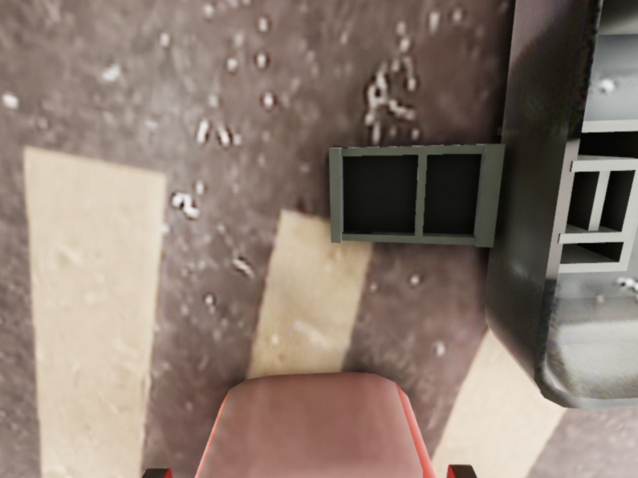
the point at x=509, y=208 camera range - 3.2 inches
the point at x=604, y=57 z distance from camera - 3.3 inches
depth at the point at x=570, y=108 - 2.4 inches
